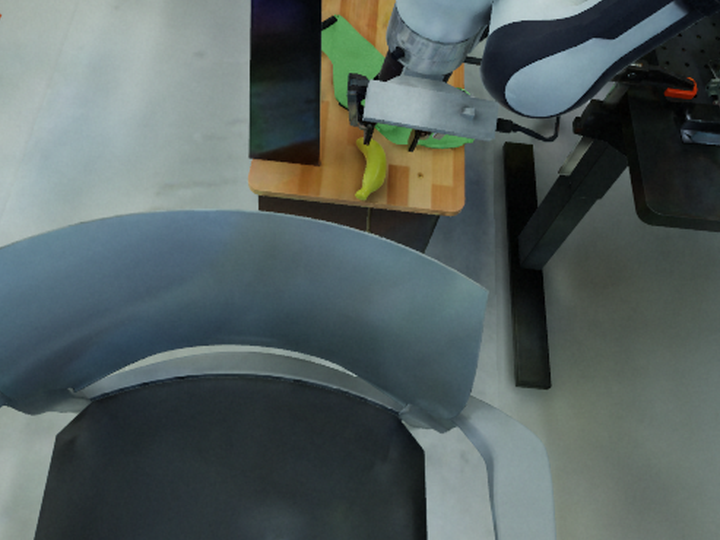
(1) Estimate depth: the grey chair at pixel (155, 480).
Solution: roughly 0.816 m
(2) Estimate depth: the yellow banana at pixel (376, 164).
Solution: roughly 0.896 m
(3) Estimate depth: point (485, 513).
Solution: roughly 1.305 m
